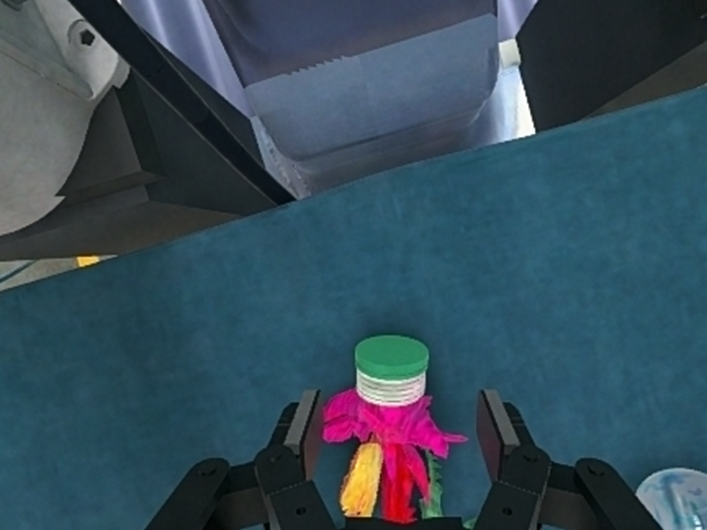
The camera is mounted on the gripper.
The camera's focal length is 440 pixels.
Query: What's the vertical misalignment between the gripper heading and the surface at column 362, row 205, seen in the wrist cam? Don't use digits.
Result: Up seventy-one millimetres
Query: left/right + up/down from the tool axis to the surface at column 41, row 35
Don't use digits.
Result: Left one hundred seventy-five millimetres, up one hundred fifty-seven millimetres
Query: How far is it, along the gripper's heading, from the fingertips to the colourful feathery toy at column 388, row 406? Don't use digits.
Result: Fifty-one millimetres
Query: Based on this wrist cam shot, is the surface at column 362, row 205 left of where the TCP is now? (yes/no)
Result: Yes
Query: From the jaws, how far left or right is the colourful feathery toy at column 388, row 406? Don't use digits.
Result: Left six millimetres
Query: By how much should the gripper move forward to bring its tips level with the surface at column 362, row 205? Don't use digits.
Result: One hundred seven millimetres
